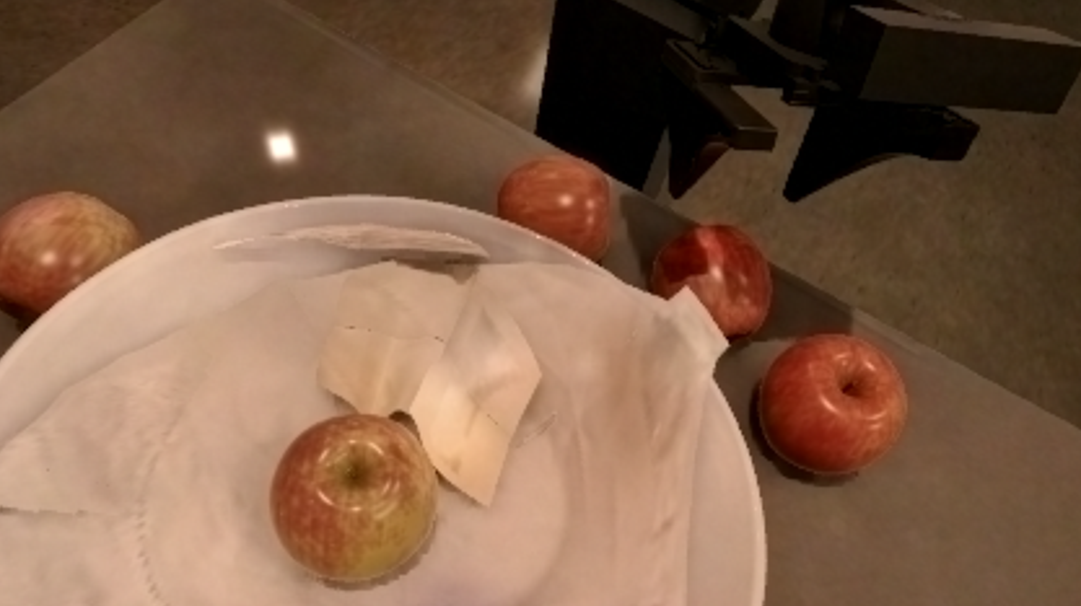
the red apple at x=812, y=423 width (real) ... 0.082 m
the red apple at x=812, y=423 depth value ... 0.412 m
